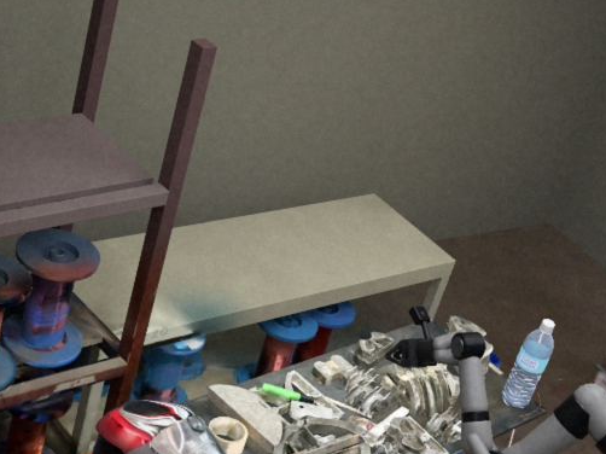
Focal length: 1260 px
The clear water bottle located at (532, 361) vs the point at (155, 81): is the first one nearer the camera?
[A] No
[B] Yes
B
What's the camera's distance to the grey half-moon block located at (258, 417)?
[A] 2.94 meters
[B] 1.43 meters
[C] 0.34 meters
[D] 0.70 meters
A
I need to know which of the point at (215, 438) and the point at (179, 213) is farther from the camera.
[A] the point at (179, 213)
[B] the point at (215, 438)
A
How far is the ribbed metal form located at (377, 405) from where the picture was taken?
[A] 3.16 meters
[B] 2.24 meters
A
Compute the norm of the vector from the point at (425, 399) to the clear water bottle located at (532, 361).
[A] 0.20 meters
[B] 0.43 meters
[C] 0.29 meters
C
Estimate the distance between the camera and the point at (372, 350).
[A] 3.31 meters
[B] 5.88 meters
A
i need the depth for the point at (277, 9)
[A] 2.26 meters
[B] 1.12 meters
[C] 4.58 meters
C
